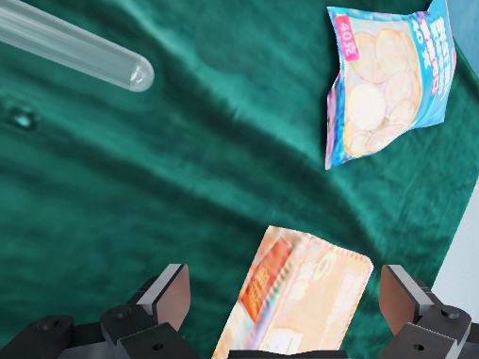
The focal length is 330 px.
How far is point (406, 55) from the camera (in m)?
0.26
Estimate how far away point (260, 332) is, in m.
0.24
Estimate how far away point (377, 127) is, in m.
0.27
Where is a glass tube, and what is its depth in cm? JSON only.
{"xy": [44, 40], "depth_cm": 14.9}
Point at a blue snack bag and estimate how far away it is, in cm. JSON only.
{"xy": [388, 83], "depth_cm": 25.4}
